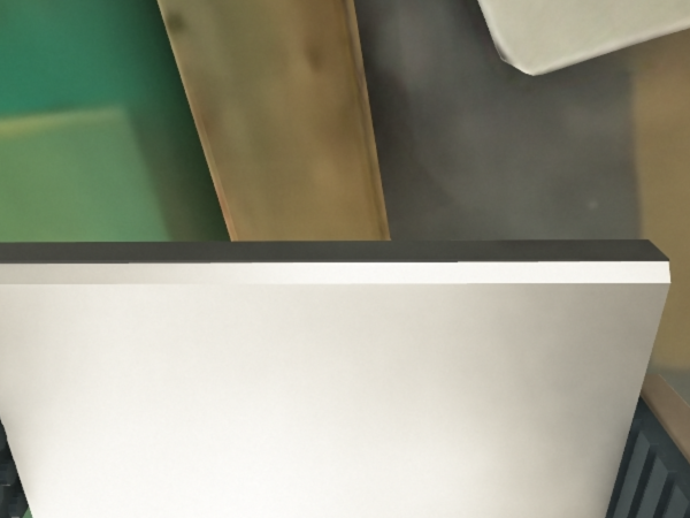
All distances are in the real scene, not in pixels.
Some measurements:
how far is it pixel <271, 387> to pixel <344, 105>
64 millimetres
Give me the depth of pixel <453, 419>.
76 millimetres
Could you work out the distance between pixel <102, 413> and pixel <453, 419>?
44 millimetres
